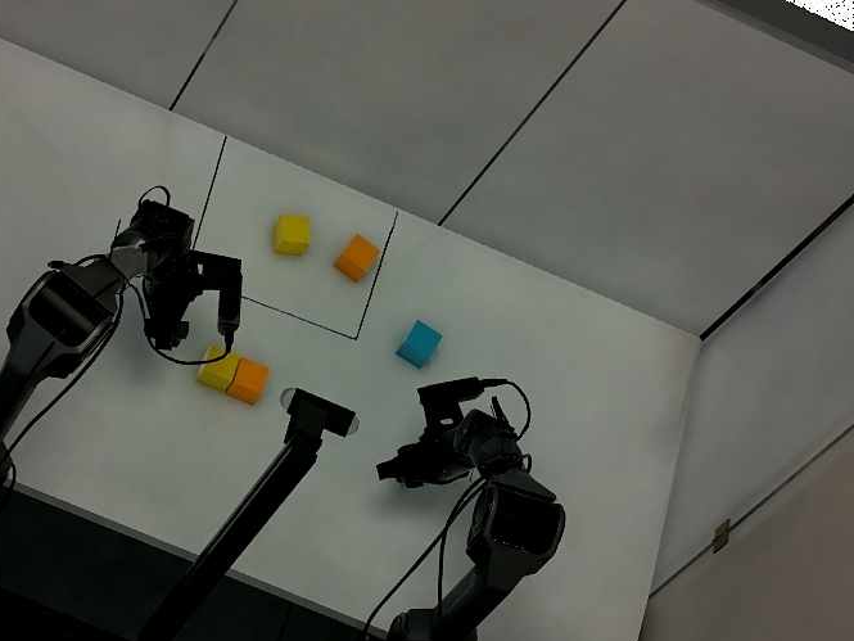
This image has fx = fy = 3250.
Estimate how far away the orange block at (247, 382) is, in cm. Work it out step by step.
Actual size ≈ 5.5 cm
Opposite edges: (240, 400), (256, 362)
Size in the image = √((256 − 240)² + (400 − 362)²) = 41 px
Depth = focal length × actual size ÷ size in the image = 3250 × 5.5 ÷ 41 = 436.0 cm
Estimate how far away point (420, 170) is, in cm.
434.4
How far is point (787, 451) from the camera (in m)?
4.024
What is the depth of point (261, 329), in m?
4.298
